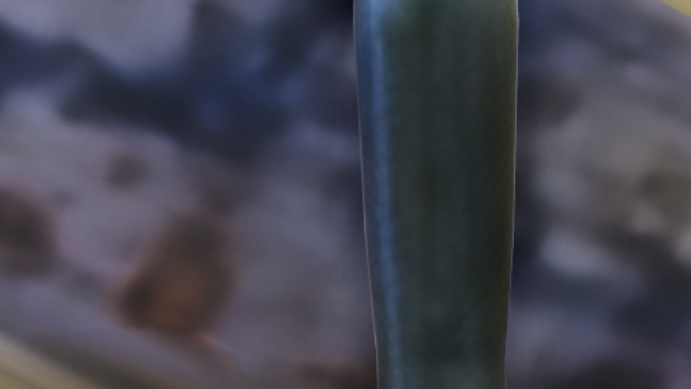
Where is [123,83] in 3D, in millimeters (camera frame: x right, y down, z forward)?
(-41, -21, 187)

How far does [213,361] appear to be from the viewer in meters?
0.20

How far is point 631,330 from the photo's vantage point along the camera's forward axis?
187 millimetres

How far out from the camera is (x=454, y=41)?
0.15 metres

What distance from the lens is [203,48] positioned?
0.605ft

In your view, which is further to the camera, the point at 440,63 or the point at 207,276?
the point at 207,276

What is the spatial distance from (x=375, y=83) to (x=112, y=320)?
2.90 inches

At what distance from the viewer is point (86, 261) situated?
0.20 metres

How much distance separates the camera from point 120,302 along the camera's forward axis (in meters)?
0.20

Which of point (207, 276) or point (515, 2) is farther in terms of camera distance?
point (207, 276)

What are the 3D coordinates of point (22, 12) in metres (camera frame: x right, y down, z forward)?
(-0.059, -0.034, 0.186)

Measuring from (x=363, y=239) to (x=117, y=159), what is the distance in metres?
0.05

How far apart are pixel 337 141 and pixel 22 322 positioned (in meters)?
0.07

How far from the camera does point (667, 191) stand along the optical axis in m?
0.18

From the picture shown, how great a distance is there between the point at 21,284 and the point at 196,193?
39 millimetres

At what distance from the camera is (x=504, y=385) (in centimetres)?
17.5

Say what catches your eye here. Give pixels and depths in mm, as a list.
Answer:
- dark handled chisel (440, 294): 165 mm
